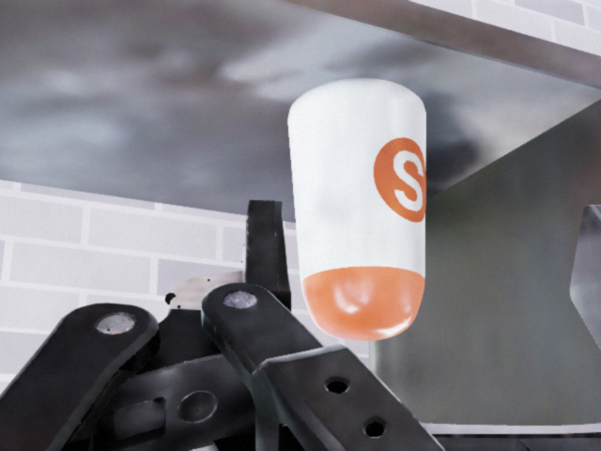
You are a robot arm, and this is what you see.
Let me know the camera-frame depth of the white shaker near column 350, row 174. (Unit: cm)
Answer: 19.4 cm
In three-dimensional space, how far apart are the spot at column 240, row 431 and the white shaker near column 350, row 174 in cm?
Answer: 8.0 cm
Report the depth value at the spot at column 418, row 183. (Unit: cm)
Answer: 20.0 cm
